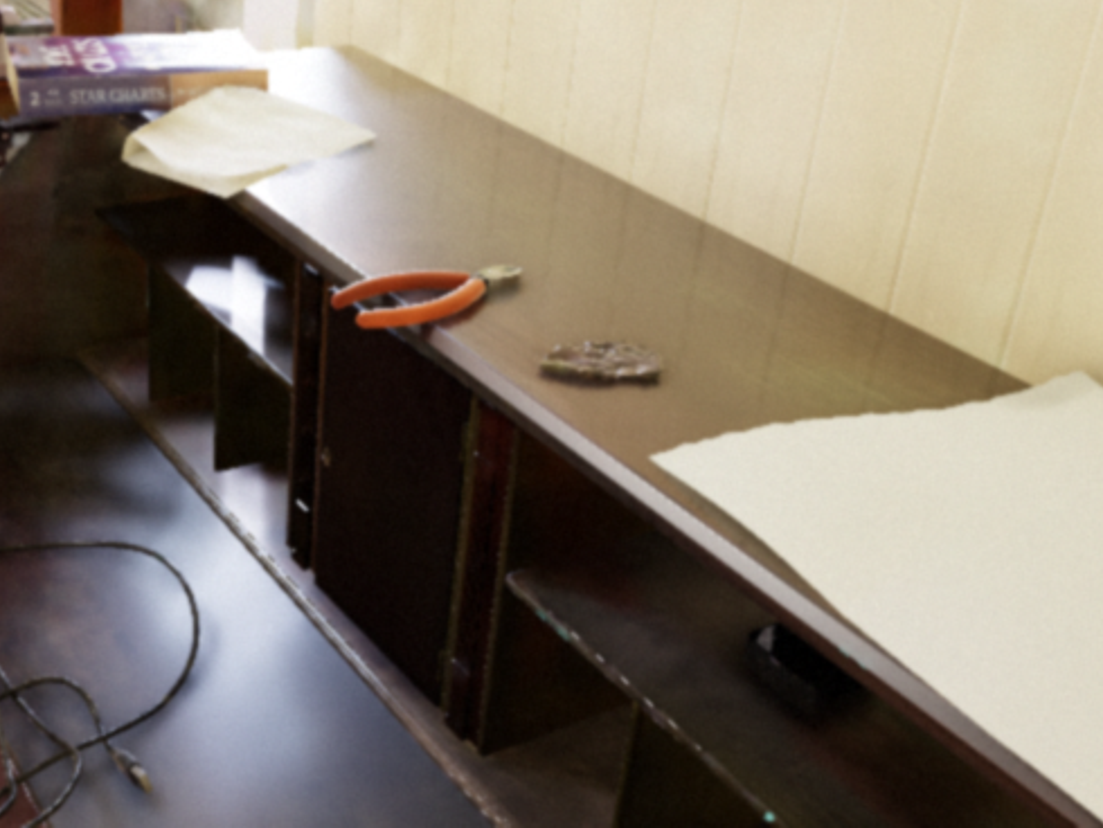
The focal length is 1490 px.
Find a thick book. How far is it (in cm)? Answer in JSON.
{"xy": [138, 66], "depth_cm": 113.8}
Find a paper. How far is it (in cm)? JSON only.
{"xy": [235, 142], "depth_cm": 107.2}
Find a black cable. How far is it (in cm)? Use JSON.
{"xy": [131, 768], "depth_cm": 83.9}
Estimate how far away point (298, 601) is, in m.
1.01
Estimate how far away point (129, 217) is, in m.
1.26
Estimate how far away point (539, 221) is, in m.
0.98
